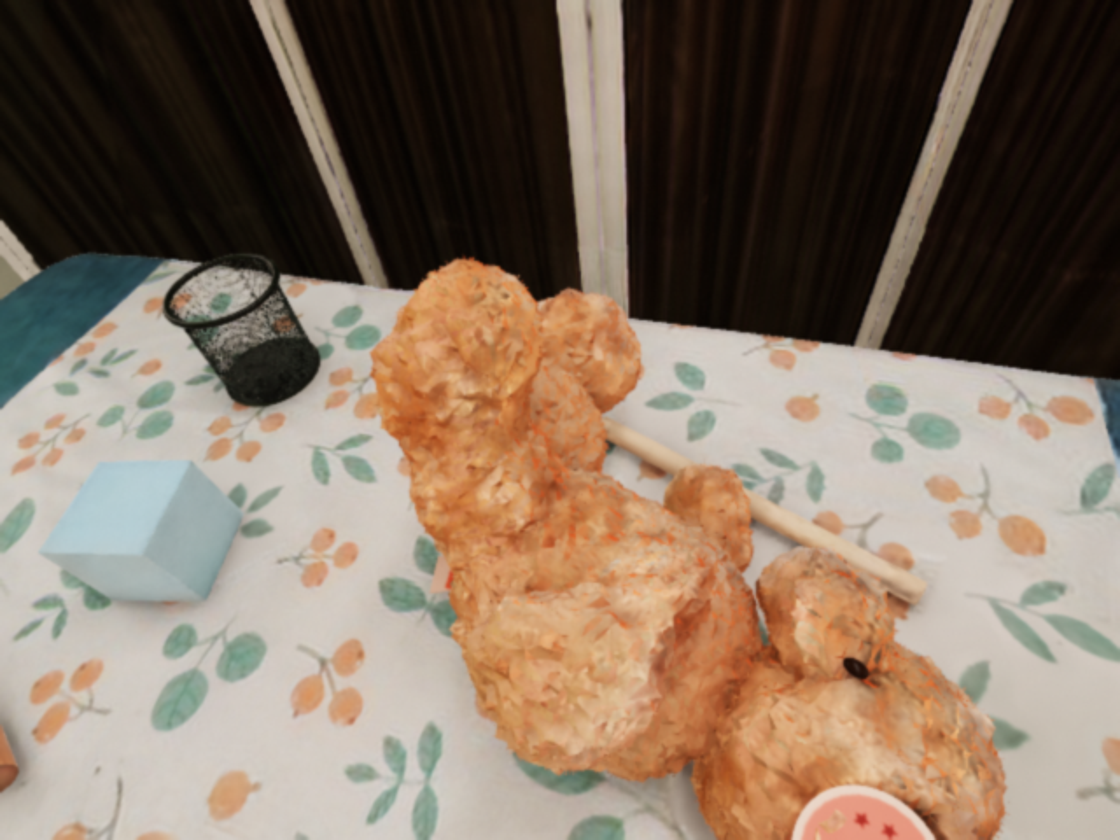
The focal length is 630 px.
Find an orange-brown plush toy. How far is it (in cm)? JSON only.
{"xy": [548, 606], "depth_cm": 24.7}
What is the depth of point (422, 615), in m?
0.40
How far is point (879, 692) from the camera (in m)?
0.24
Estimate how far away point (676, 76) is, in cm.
68.1
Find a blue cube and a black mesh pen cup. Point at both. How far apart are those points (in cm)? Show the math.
Blue cube: pixel (128, 504), depth ≈ 39.8 cm
Black mesh pen cup: pixel (259, 378), depth ≈ 52.0 cm
Gap across the image ≈ 9.1 cm
Depth gap = 52.0 − 39.8 = 12.2 cm
Total distance = √(gap across the image² + depth gap²) = √(9.1² + 12.2²) = 15.2 cm
